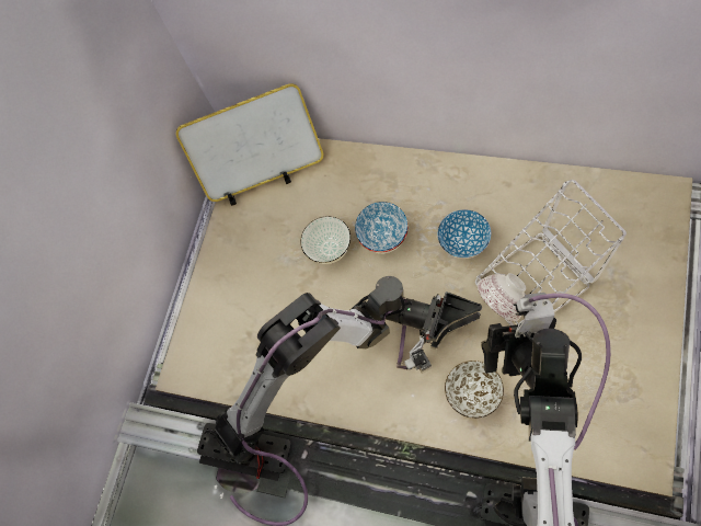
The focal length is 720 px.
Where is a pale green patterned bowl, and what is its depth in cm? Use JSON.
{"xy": [319, 246], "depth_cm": 168.6}
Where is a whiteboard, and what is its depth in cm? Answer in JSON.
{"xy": [252, 140], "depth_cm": 170.8}
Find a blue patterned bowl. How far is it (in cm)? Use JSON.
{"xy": [389, 229], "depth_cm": 166.0}
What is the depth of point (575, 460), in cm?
142.7
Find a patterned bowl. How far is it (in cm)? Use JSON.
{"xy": [457, 231], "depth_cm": 164.3}
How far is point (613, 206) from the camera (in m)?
1.623
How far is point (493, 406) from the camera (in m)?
1.461
